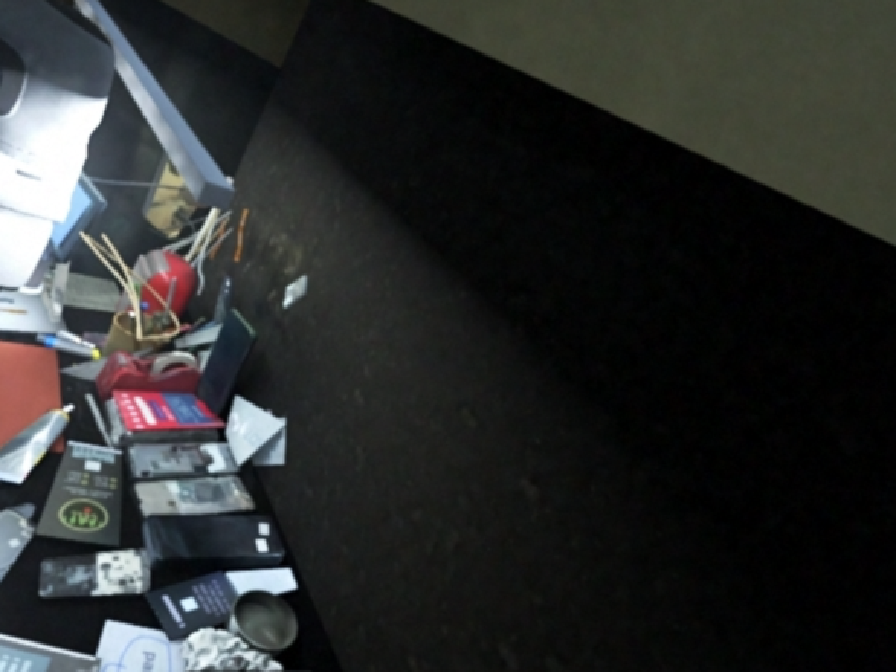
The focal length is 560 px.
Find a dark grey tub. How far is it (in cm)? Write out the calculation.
Pixel: (277, 625)
Edges: (235, 601), (291, 642)
Size in the image = √((291 - 235)² + (642 - 601)²) = 69 px
Physical size ≈ 9.4 cm
Depth = focal length × physical size / size in the image = 560 × 9.4 / 69 = 76.3 cm
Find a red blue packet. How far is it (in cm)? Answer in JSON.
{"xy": [185, 411], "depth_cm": 98.7}
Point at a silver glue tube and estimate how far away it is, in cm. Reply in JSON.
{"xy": [0, 466], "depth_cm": 74.6}
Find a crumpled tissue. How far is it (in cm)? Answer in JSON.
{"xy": [211, 646], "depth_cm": 68.1}
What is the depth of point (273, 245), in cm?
111.2
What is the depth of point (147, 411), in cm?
94.1
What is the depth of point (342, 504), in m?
0.84
